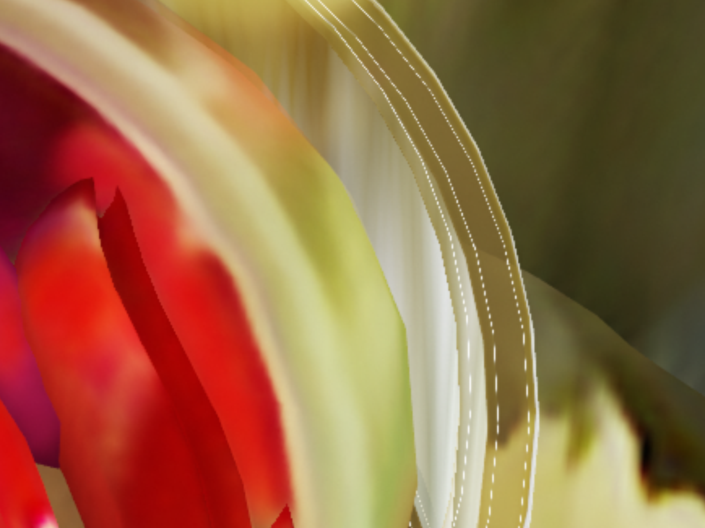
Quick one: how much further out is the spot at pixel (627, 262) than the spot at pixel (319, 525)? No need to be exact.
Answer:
8 cm.
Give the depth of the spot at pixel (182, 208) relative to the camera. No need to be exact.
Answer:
26 cm.
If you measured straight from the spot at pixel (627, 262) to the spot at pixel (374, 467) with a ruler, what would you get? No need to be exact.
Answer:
8 cm.
